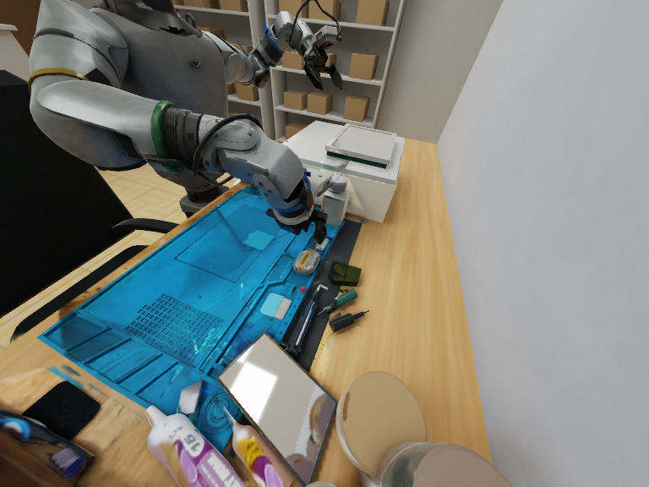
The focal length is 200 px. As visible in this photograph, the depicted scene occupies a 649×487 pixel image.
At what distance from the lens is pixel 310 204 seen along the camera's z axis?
27.3 cm

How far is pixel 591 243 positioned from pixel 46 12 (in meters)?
0.629

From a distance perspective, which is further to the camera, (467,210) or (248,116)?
(467,210)

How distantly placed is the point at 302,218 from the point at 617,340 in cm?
31.8

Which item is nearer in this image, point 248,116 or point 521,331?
point 248,116

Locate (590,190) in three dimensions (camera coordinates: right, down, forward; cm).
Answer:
(28.0, -5.6, 20.9)

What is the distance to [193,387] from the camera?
243mm

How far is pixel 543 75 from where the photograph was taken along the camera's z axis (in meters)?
0.339

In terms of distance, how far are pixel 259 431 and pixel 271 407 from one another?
2.3cm

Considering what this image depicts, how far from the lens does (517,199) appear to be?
31.2cm

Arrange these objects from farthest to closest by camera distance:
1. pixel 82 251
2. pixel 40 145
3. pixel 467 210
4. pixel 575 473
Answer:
pixel 82 251 > pixel 40 145 > pixel 467 210 > pixel 575 473

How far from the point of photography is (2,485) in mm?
155

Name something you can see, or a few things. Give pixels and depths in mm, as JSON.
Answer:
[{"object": "white tube", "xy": [169, 440], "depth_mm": 192}, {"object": "glue tube", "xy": [273, 467], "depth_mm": 202}, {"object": "black framed phone screen", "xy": [298, 421], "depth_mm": 227}, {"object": "blue toothbrush", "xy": [75, 456], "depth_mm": 194}]

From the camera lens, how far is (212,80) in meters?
0.410

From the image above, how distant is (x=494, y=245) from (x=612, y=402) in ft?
0.744

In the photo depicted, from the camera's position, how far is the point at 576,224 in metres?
0.212

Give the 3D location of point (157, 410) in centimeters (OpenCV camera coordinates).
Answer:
(-17.6, 17.6, 20.9)

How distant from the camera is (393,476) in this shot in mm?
111
